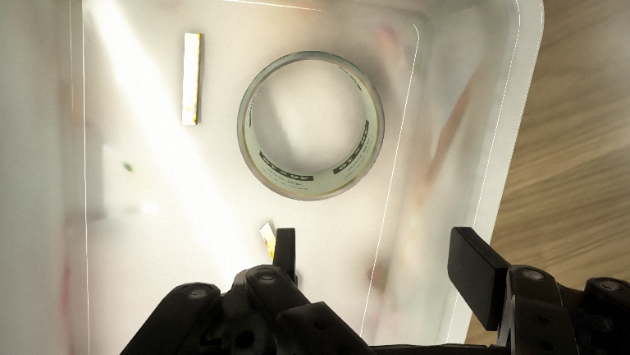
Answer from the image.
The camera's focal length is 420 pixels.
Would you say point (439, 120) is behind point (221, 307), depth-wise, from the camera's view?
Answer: yes
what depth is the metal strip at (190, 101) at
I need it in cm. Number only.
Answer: 26.6
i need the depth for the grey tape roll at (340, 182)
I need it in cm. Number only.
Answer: 24.9
